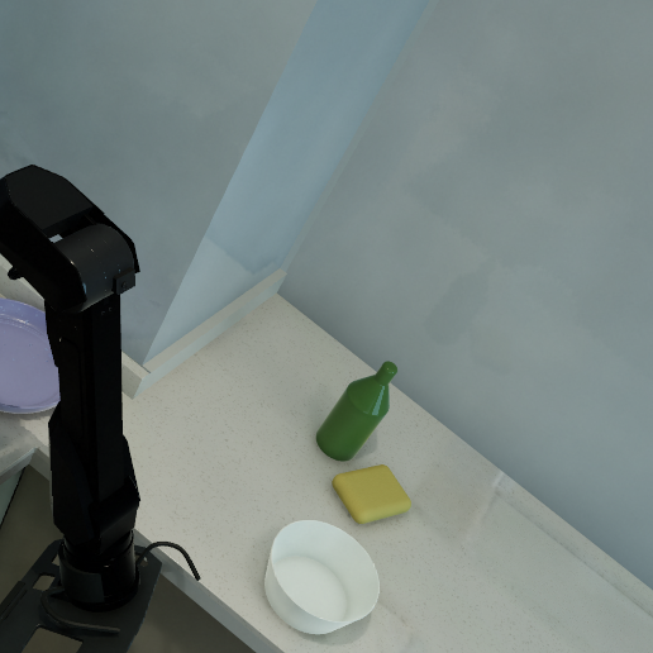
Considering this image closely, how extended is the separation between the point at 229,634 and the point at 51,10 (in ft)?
2.636

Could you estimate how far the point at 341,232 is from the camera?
65.49 inches

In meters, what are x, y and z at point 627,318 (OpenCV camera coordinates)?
(0.438, -0.010, 1.500)

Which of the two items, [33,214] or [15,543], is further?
[15,543]

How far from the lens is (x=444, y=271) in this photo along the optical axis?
160.6 centimetres

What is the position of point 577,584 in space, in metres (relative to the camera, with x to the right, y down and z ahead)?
(0.397, 0.407, 1.576)

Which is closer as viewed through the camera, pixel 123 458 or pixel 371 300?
pixel 123 458

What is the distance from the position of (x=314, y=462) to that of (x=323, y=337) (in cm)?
29.6

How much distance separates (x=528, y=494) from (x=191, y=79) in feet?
2.903

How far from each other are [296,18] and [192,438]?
0.590m

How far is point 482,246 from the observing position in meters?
1.561

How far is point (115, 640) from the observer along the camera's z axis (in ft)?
3.687

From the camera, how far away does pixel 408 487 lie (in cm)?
155.8

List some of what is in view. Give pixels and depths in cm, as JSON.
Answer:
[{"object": "yellow sponge", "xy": [370, 504], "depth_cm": 145.2}, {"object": "white container", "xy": [304, 592], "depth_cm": 131.0}, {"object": "soap bottle", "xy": [353, 416], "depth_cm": 147.1}]

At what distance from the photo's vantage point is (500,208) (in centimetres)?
152.5

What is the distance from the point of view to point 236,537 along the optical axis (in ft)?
4.365

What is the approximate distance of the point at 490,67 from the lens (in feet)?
4.778

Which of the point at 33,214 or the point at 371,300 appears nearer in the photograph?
the point at 33,214
